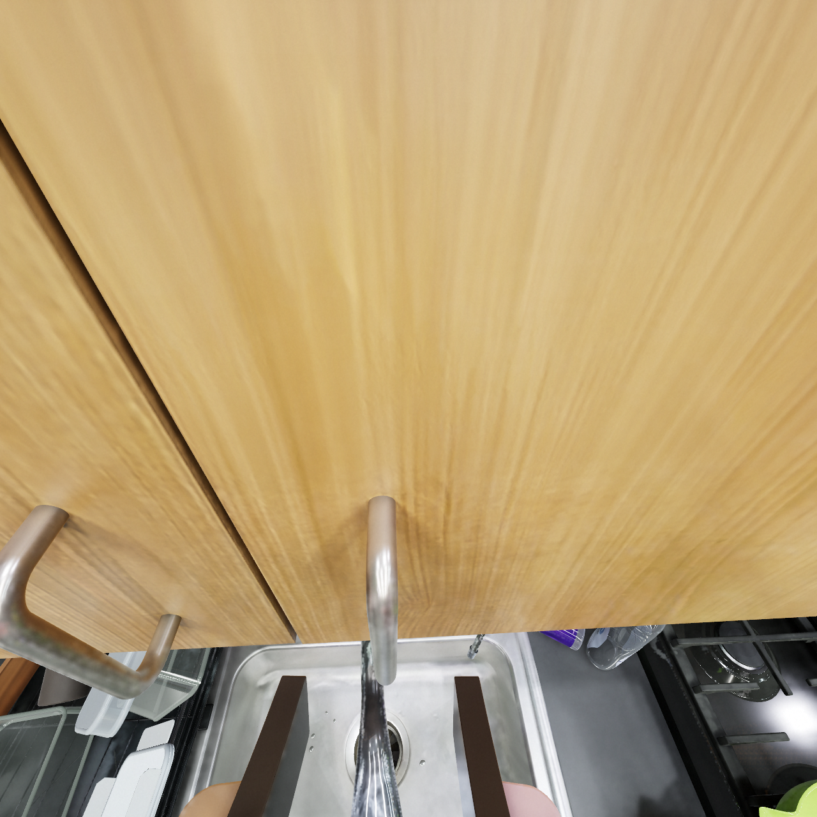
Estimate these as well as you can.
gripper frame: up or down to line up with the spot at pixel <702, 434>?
up
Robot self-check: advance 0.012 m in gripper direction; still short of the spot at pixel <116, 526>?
yes
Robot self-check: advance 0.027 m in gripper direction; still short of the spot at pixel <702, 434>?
no
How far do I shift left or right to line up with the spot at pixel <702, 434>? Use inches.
right by 3.8 in
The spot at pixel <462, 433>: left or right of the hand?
right
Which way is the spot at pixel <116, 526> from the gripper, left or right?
left
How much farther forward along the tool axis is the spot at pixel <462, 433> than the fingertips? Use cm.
0.6 cm
